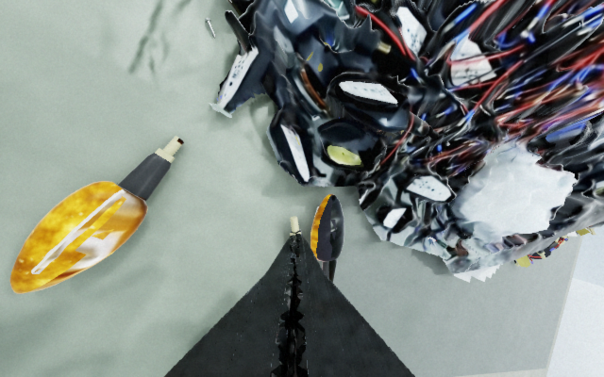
### How far does the hand have to reach forward to get level with the surface at (440, 157) in mm?
Approx. 194 mm

### What lateral correction lines the TCP up with the surface at (440, 157) in mm?
Right 207 mm

### Work out how far left or right the surface at (487, 165) is from the claw. Use mm.
Right 283 mm

### The distance from the gripper fingertips to the surface at (321, 205) is what in mm?
Approx. 114 mm

